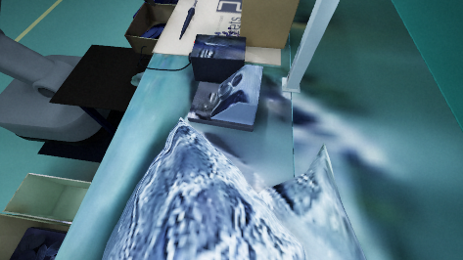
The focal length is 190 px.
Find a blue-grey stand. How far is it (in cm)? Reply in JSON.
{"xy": [210, 109], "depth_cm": 42.2}
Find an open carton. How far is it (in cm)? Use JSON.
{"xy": [30, 193], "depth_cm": 90.1}
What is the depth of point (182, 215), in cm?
27.4
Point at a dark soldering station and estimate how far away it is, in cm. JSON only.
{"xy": [213, 49], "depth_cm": 43.3}
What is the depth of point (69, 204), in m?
1.038
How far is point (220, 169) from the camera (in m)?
0.325
